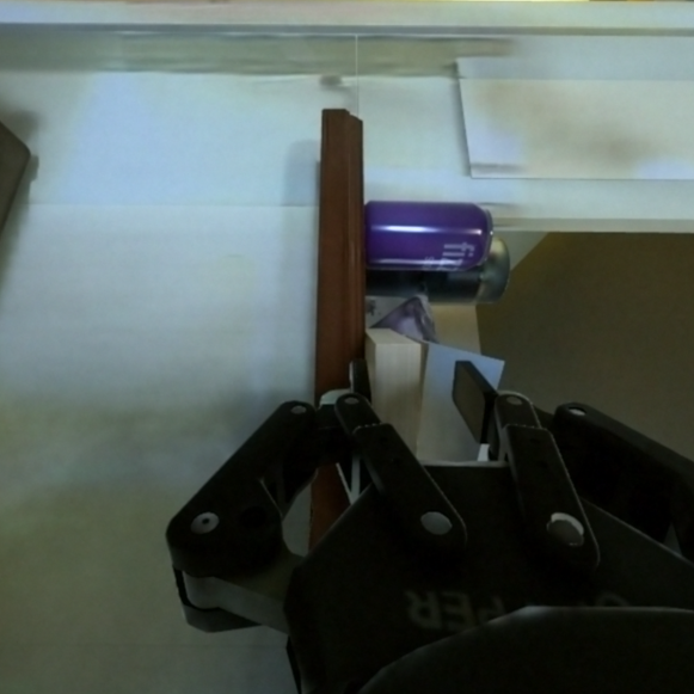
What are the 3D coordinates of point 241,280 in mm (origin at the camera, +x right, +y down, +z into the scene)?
(-108, -71, 343)

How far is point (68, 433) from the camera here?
305 mm

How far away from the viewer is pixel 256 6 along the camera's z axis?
1.415 feet

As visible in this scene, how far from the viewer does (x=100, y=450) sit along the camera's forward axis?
302 millimetres

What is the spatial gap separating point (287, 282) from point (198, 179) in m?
0.167

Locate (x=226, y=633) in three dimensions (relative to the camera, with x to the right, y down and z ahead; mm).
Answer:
(-92, 214, 272)

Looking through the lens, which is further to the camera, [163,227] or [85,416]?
[163,227]

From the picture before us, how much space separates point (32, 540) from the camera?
0.285m

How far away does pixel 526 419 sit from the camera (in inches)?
4.40

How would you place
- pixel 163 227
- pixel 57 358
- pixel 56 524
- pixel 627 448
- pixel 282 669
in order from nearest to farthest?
pixel 627 448, pixel 282 669, pixel 56 524, pixel 57 358, pixel 163 227

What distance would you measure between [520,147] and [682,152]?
0.621ft

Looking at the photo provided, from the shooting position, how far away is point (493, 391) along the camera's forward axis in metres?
0.134

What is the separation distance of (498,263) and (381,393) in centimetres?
31.5

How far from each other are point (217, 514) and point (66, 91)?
58.4 centimetres

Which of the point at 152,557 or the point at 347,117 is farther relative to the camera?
the point at 347,117

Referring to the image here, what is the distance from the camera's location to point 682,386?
142.1 cm

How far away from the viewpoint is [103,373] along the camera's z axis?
0.318 metres
